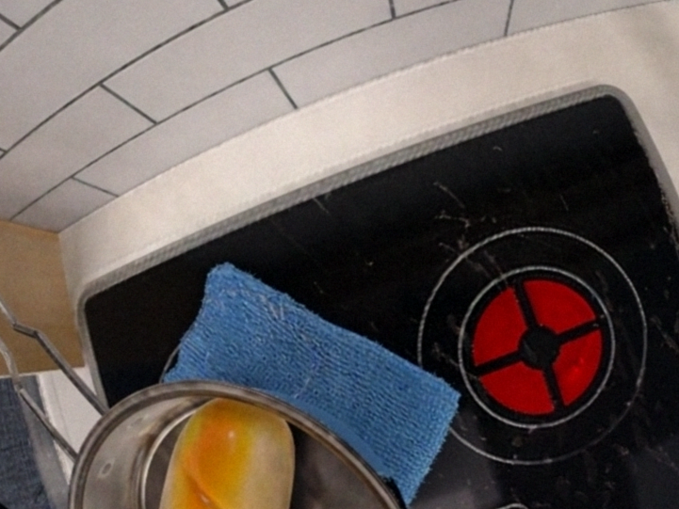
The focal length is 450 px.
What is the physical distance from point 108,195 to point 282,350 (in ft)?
0.387

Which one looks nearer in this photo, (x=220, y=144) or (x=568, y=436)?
(x=568, y=436)

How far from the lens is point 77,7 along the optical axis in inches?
3.79

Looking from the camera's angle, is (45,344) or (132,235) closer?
(45,344)

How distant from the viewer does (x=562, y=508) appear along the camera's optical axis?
0.141 m

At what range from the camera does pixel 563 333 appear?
152 millimetres

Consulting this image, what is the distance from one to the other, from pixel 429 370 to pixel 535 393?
41mm

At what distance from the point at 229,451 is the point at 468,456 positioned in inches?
3.94

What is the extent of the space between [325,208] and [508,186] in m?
0.072

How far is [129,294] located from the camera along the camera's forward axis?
7.61 inches

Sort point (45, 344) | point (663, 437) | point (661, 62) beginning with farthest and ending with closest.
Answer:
point (661, 62) → point (663, 437) → point (45, 344)

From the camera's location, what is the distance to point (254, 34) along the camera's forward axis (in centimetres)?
13.6

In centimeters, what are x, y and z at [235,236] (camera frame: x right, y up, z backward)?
(-4.3, 0.8, -18.5)

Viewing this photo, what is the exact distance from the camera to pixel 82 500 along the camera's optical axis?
0.098 metres

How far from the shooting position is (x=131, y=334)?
0.191m

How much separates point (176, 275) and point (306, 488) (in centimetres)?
11.2

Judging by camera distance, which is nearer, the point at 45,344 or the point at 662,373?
the point at 45,344

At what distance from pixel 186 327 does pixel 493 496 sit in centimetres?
14.3

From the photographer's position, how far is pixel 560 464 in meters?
0.145

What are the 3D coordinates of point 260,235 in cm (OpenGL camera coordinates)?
(-3.2, 0.8, -18.3)

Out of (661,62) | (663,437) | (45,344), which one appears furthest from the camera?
(661,62)

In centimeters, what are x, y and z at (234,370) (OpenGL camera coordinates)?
(-4.2, -4.5, -17.1)

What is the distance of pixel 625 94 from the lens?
0.517ft
